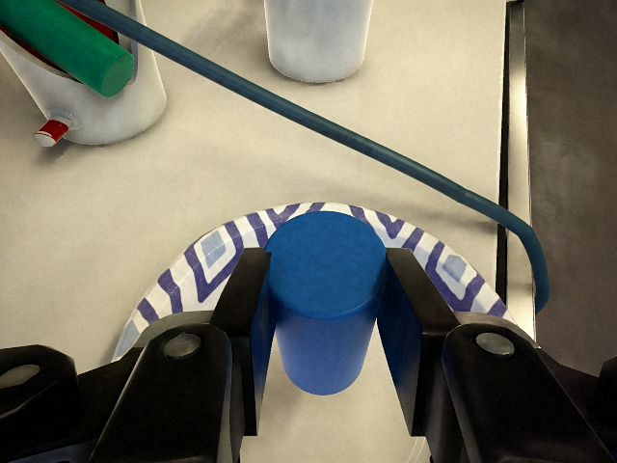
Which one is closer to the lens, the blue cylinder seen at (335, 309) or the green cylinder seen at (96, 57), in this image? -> The blue cylinder
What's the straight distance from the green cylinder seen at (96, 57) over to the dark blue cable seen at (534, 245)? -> Approximately 25.4 cm
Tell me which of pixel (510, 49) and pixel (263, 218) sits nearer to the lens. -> Pixel (263, 218)
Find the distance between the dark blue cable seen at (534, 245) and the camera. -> Approximately 21.6 cm
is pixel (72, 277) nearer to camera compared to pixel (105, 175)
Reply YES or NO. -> YES
